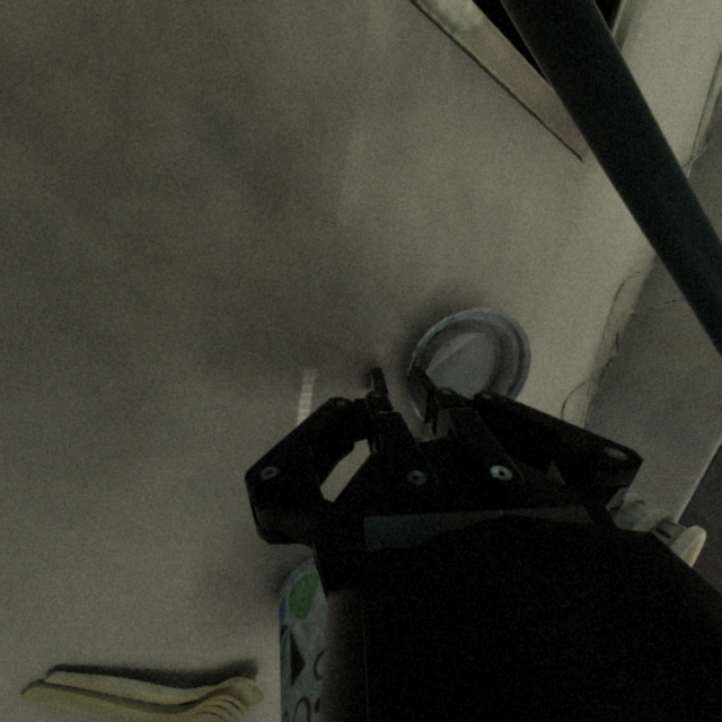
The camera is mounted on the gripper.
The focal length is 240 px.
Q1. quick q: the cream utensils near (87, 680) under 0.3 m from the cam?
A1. yes

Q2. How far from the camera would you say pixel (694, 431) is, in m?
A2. approx. 0.261 m

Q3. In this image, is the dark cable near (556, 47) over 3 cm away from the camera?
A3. yes

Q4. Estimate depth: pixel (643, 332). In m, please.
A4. approx. 0.299 m

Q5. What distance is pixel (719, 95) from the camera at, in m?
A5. approx. 0.253 m

